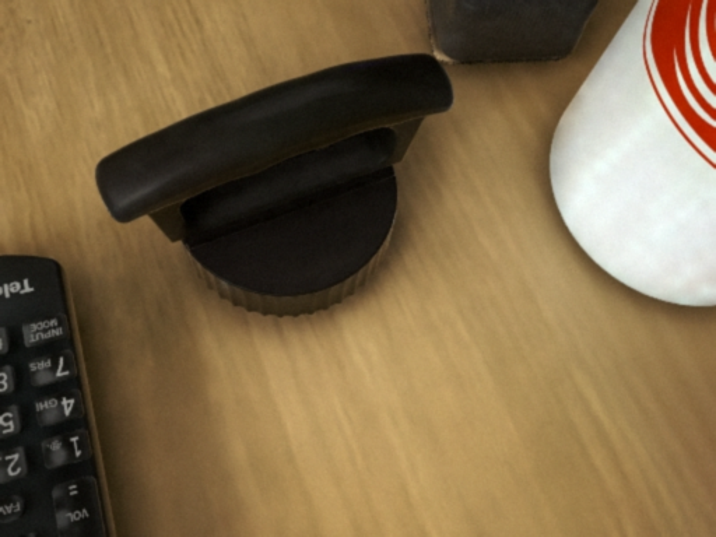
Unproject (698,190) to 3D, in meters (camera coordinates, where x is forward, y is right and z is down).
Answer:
(0.165, 0.084, -0.019)

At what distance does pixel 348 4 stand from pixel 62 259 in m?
0.136

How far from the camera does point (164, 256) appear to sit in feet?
0.693

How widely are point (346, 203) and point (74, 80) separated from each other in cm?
10.8

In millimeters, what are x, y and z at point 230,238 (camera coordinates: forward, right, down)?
(192, -37, -9)

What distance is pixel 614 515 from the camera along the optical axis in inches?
7.73

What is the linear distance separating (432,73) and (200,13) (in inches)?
4.43

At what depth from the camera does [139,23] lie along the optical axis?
0.239m

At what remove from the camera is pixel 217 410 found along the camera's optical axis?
0.197 m

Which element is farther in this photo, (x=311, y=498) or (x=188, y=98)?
(x=188, y=98)

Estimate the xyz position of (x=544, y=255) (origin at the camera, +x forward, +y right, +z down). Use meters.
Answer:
(0.222, 0.062, -0.004)

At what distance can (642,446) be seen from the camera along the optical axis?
204 millimetres

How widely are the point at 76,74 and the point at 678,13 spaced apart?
7.35 inches

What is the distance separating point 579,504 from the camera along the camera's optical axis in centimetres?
19.7

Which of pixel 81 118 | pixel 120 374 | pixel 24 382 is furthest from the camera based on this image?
pixel 81 118

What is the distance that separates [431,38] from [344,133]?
0.098 meters

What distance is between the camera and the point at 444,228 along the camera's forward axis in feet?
0.729

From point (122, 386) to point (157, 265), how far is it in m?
0.039

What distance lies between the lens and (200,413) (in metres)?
0.196

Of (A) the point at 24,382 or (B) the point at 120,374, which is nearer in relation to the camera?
(A) the point at 24,382

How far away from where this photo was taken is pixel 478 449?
7.85 inches

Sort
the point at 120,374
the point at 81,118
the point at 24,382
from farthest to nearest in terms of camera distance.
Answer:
the point at 81,118
the point at 120,374
the point at 24,382

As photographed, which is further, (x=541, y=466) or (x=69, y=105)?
(x=69, y=105)
